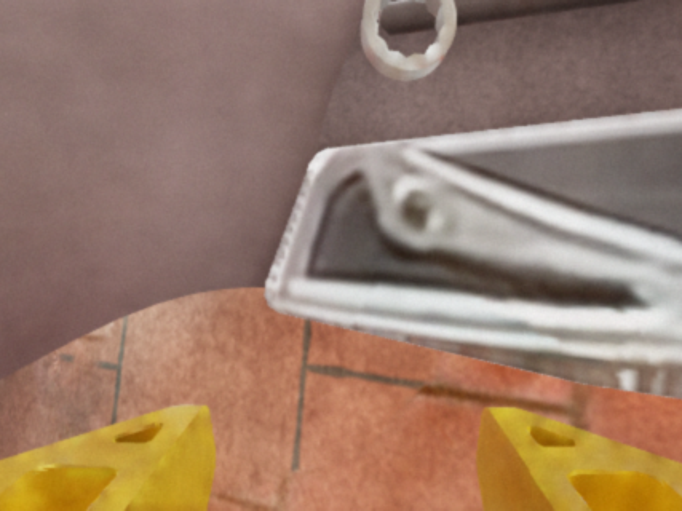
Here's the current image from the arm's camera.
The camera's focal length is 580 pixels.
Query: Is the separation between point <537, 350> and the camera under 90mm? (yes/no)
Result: No.
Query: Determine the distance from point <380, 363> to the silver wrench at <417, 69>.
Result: ~507mm
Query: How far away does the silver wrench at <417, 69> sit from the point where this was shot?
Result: 120mm from the camera.
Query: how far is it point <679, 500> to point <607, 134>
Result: It comes to 158mm.
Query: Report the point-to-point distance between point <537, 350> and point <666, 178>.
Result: ~70mm
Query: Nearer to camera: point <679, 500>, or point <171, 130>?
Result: The nearer one is point <679, 500>.
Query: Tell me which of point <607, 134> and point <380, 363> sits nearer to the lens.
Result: Pretty sure it's point <607, 134>.
